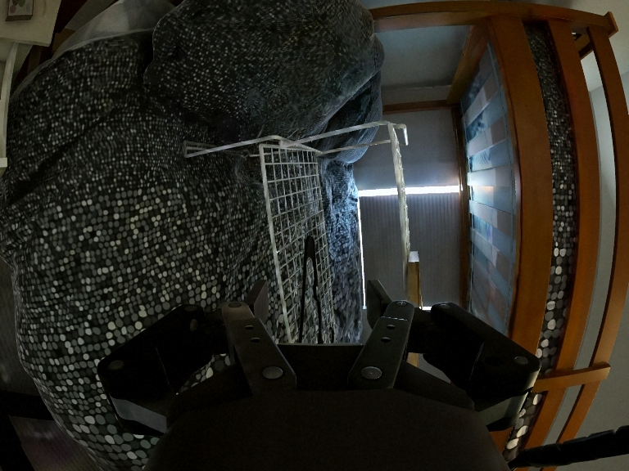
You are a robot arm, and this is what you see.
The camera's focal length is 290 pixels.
camera depth of the surface at (391, 112): 153.4 cm
the white wire rack at (265, 186) camera range: 41.6 cm
range offset the surface at (546, 296) behind the surface at (46, 244): 27.4 cm
estimated depth of the surface at (364, 65): 66.3 cm
the surface at (142, 204) camera distance: 38.0 cm
the surface at (61, 432) depth (from camera): 57.9 cm
